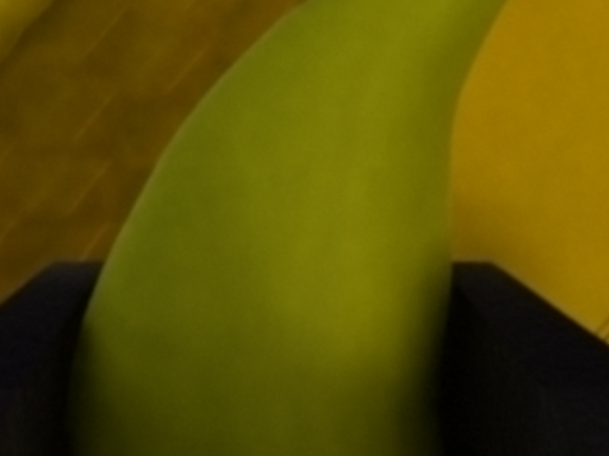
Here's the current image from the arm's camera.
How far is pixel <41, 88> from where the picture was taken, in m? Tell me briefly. About 0.15 m from the camera.
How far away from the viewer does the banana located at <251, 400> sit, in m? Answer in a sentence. The camera is 0.09 m from the banana located at <251, 400>.
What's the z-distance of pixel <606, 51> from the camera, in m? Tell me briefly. 0.21 m or so.
